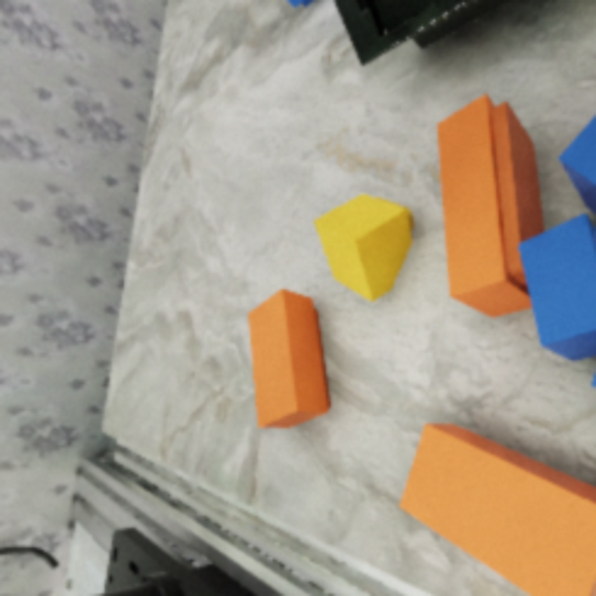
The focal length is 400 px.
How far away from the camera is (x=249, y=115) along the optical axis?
346mm

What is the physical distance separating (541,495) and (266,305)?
163 mm

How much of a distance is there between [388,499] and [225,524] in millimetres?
176

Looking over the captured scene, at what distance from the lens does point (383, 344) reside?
18.1cm

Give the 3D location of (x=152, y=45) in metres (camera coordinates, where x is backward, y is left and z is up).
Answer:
(-0.615, 0.140, 0.277)

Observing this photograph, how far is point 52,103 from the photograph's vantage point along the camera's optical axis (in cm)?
54.9

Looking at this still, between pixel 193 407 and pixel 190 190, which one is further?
pixel 190 190

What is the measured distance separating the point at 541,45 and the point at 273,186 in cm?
17.6

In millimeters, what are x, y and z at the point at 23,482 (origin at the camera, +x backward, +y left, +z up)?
(-479, 263, -206)

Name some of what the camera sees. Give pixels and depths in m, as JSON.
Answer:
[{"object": "orange toy brick", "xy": [546, 546], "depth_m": 0.081}]

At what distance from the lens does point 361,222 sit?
17.7 cm

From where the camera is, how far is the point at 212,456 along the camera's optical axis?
28.2cm

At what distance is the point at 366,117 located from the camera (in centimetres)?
23.3

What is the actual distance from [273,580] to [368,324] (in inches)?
6.16

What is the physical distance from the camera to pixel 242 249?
12.27 inches

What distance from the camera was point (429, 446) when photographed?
0.120 meters
